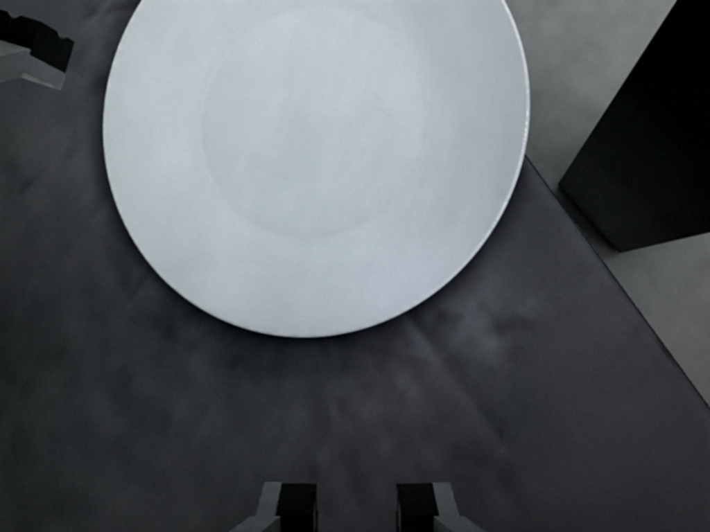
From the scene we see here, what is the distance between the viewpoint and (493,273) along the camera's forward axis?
247 millimetres

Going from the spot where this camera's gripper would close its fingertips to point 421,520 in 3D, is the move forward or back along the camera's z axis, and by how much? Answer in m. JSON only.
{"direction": "back", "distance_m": 0.020}

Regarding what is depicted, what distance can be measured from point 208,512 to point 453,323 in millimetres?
132

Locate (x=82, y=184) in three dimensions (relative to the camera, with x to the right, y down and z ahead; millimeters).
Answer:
(-124, -37, 287)

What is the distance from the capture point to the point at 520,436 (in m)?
0.24

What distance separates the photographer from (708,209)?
520 mm

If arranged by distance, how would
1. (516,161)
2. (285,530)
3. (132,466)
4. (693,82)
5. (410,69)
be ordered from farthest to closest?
(693,82)
(132,466)
(410,69)
(516,161)
(285,530)

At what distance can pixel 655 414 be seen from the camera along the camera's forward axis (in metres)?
0.23

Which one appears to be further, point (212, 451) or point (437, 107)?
point (212, 451)

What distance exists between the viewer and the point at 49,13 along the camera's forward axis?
0.963 feet

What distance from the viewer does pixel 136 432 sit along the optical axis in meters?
0.28

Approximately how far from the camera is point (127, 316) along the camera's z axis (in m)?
0.28

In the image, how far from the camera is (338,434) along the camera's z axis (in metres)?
0.26

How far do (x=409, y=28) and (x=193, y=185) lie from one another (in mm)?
110

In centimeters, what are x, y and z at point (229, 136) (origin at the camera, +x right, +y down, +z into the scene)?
(-5.3, -5.5, 26.8)

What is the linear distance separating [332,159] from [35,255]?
14.8 centimetres

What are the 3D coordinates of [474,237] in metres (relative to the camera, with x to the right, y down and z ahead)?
(0.044, -0.010, 0.233)

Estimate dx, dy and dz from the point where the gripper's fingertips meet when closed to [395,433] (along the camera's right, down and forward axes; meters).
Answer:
(0.016, 0.001, 0.077)

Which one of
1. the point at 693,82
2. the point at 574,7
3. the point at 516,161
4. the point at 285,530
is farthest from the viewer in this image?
the point at 574,7

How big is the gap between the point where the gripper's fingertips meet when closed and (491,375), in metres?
0.09

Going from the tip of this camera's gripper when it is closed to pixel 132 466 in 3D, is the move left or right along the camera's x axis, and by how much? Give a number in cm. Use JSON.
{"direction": "left", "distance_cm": 9.9}

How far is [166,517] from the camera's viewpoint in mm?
274

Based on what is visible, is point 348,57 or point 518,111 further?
point 348,57

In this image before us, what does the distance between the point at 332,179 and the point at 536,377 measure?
0.367ft

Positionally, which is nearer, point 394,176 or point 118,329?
point 394,176

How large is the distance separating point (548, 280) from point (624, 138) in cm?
38.7

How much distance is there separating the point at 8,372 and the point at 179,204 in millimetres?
118
